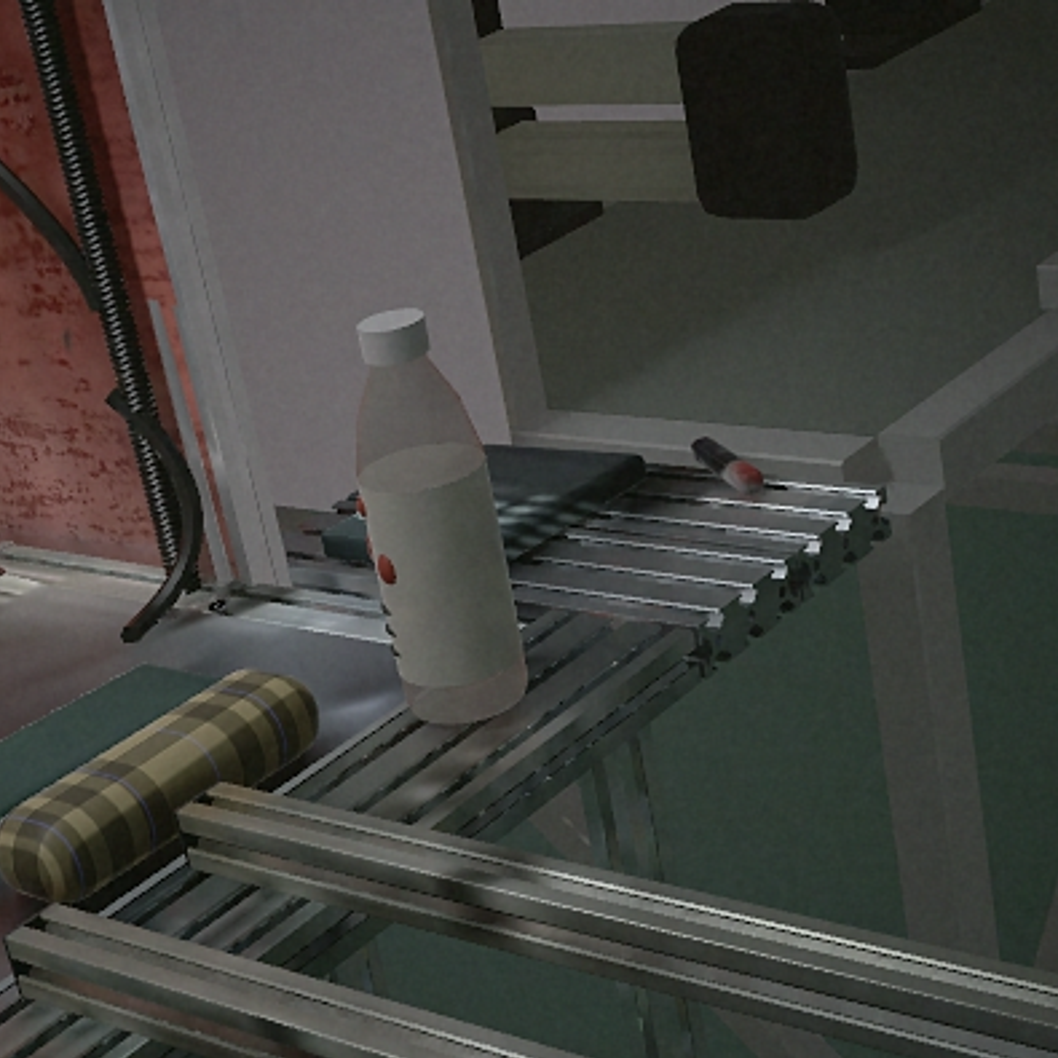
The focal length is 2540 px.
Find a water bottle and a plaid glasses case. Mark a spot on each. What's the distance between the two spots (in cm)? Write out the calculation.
Water bottle: at (429, 617), depth ≈ 117.8 cm
Plaid glasses case: at (87, 853), depth ≈ 109.5 cm
Offset in the image plane ≈ 18.0 cm
Depth offset = 117.8 - 109.5 = 8.3 cm
Distance = √(offset in the image plane² + depth offset²) = √(18.0² + 8.3²) = 19.8 cm
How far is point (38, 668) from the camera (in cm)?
136.6
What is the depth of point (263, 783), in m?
1.186
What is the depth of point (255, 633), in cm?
135.1
